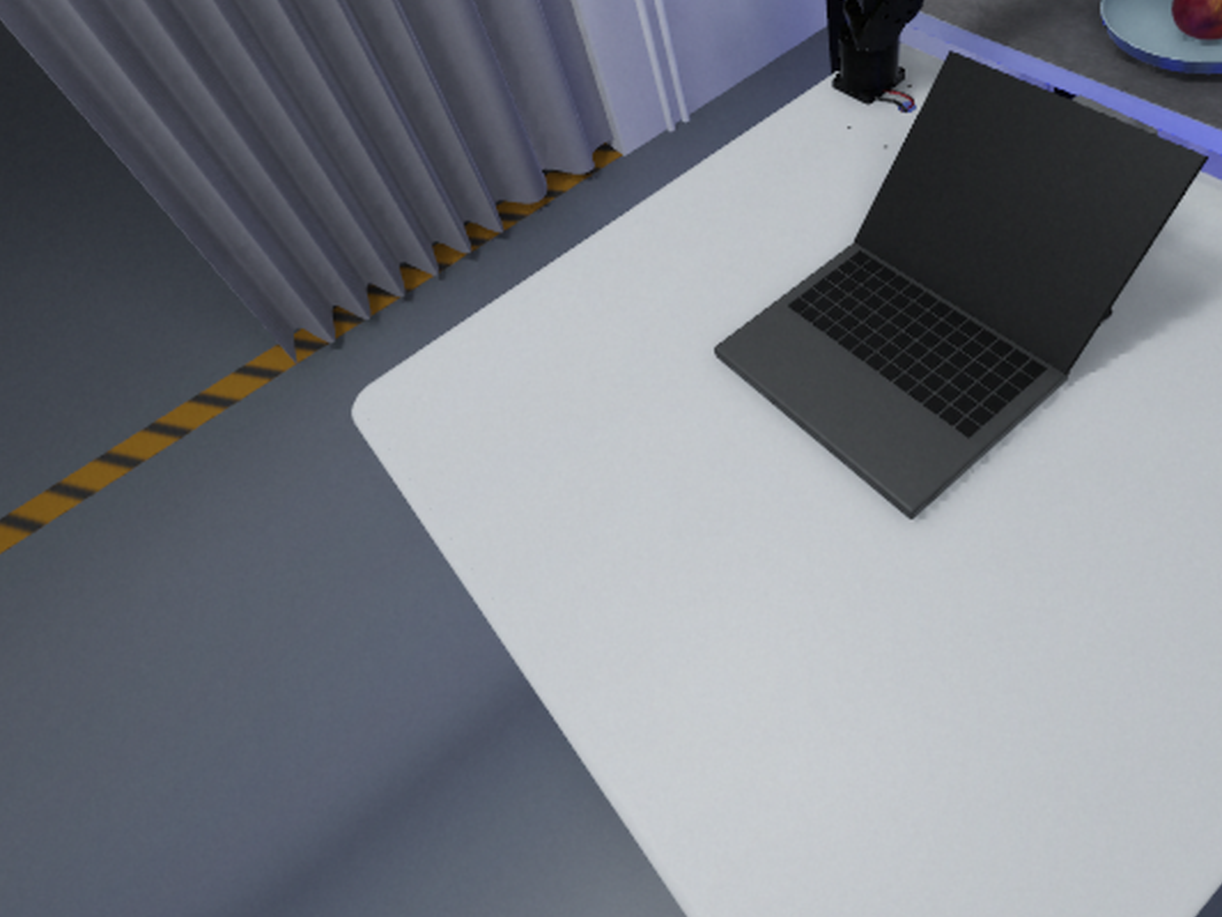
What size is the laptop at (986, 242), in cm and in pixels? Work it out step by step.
Actual size ≈ 32.0 cm
Endpoints: (825, 447), (1093, 108)
Size in the image = √((1093 − 825)² + (447 − 108)²) = 432 px
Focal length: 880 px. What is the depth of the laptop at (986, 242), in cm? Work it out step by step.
Distance = focal length × actual size / size in the image = 880 × 32.0 / 432 = 65.2 cm
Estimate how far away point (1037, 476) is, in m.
0.631
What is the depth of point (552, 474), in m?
0.713
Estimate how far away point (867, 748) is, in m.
0.539
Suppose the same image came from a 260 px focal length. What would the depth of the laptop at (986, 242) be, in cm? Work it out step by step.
Distance = focal length × actual size / size in the image = 260 × 32.0 / 432 = 19.3 cm
